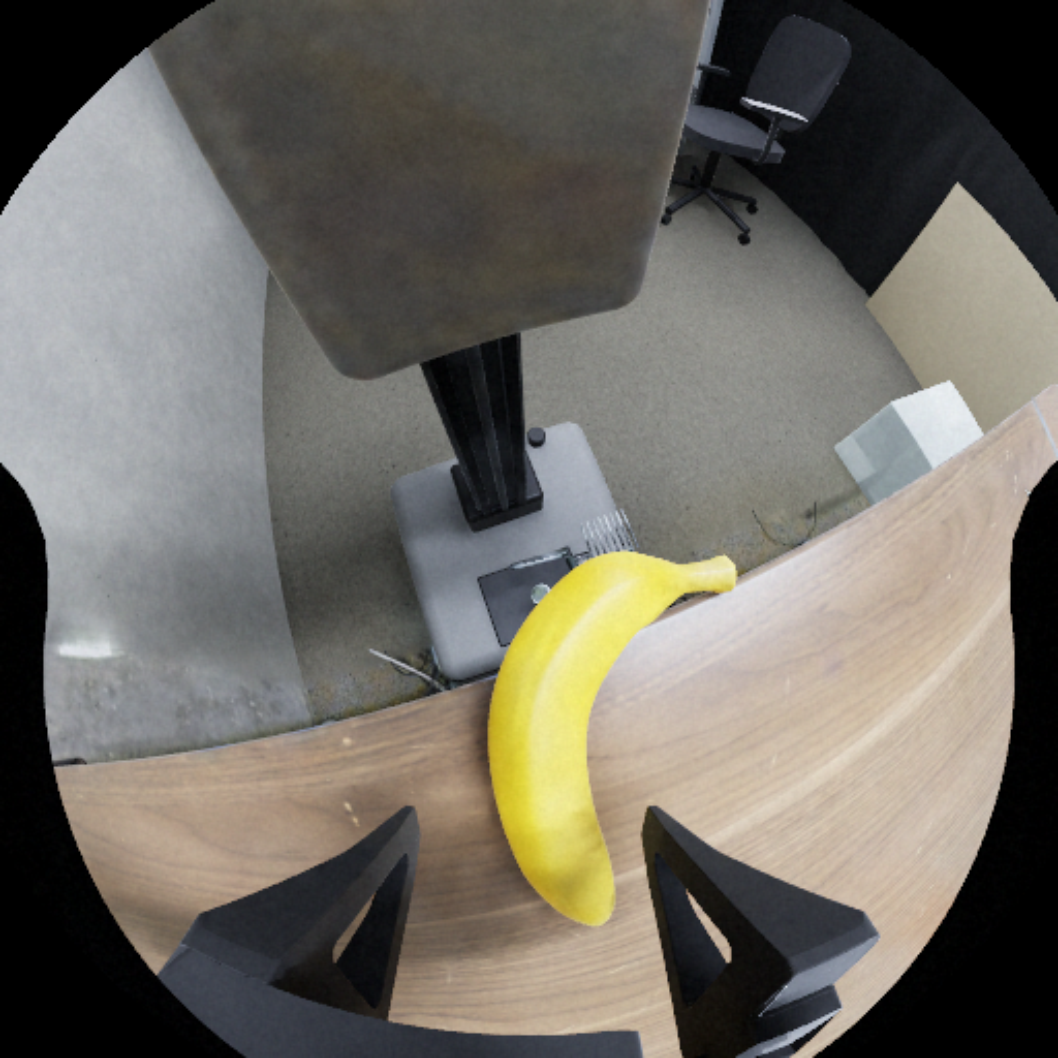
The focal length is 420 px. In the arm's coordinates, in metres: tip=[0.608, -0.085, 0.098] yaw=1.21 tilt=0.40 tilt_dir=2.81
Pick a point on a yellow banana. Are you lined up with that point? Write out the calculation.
Yellow banana: pixel (554, 744)
Where the gripper would land: (531, 804)
Gap right in the image: about 0.008 m
Gap up in the image: about 0.022 m
Image right, in the arm's axes = (cos(yaw), sin(yaw)) = (cos(1.21), sin(1.21)) = (0.353, 0.936)
Image up, in the arm's axes = (-sin(yaw), cos(yaw)) = (-0.936, 0.353)
Move = gap right * image right + gap up * image up = 0.008 * (0.353, 0.936) + 0.022 * (-0.936, 0.353) = (-0.018, 0.015) m
New position = tip + move = (0.608, -0.085) + (-0.018, 0.015) = (0.590, -0.070) m
Length of the move = sqrt((-0.018)^2 + 0.015^2) = 0.023 m
Lined up (within 0.02 m)? 0.023 >= 0.02, so no
